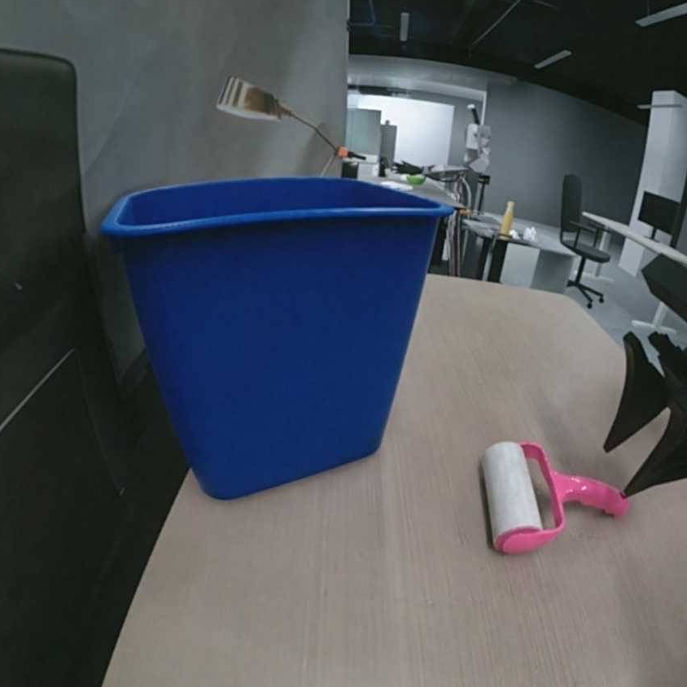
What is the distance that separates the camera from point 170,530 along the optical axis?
0.876ft

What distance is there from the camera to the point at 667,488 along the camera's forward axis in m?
0.308

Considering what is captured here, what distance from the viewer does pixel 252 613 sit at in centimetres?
21.5

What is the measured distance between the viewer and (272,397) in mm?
258

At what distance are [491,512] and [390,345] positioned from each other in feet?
0.560

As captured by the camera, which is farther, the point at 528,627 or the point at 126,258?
the point at 528,627

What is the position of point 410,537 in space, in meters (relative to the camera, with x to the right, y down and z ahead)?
(0.057, 0.163, 0.282)

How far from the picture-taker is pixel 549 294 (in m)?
0.831

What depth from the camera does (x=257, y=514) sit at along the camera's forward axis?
0.293 meters

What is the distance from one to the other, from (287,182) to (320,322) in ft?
0.629

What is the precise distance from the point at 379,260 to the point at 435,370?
0.991ft

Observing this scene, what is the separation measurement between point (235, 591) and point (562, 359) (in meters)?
0.581

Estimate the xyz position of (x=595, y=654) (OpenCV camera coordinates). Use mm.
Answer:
(197, 240, 169)

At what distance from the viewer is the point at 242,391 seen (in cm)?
24.2

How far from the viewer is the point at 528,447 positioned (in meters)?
0.331

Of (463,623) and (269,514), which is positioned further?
(269,514)
